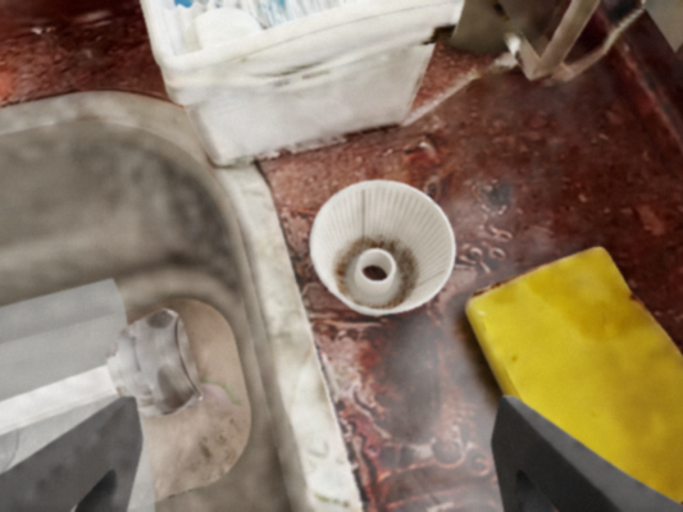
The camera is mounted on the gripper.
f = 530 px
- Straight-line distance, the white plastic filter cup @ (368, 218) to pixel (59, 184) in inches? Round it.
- It's about 8 inches.
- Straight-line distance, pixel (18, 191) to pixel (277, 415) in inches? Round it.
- It's about 9 inches.
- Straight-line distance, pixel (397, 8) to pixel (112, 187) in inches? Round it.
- It's about 9 inches.
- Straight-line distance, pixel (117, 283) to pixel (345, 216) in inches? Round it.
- It's about 12 inches.
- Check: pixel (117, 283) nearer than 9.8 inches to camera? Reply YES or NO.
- NO
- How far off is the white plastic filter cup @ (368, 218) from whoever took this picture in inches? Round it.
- Looks like 10 inches.
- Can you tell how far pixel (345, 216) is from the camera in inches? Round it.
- I'd say 10 inches.
